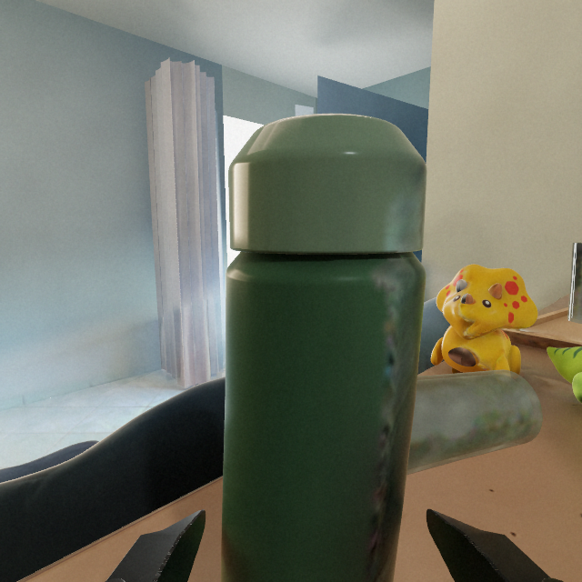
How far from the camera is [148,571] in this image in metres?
0.101

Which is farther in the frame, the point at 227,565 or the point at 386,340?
the point at 227,565

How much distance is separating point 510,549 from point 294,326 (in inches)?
3.57

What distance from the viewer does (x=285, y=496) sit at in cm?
11.2

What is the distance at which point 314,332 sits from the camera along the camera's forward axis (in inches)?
4.05

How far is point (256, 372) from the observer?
111mm

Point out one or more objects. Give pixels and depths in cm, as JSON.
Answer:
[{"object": "yellow toy dinosaur", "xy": [476, 322], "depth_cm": 40.0}]

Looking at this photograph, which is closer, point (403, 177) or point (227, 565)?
point (403, 177)

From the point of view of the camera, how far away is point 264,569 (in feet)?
0.390

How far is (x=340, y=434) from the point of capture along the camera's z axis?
10.7cm

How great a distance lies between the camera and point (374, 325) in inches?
4.12

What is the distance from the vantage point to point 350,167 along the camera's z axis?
0.098 metres

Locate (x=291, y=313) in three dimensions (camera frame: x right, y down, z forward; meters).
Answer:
(0.000, 0.006, 0.103)

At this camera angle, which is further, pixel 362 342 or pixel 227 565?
pixel 227 565

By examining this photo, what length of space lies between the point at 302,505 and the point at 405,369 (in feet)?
0.162

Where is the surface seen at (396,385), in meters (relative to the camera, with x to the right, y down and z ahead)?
(0.031, 0.028, 0.112)

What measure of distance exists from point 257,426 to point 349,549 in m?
0.047

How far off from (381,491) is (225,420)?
0.178 ft
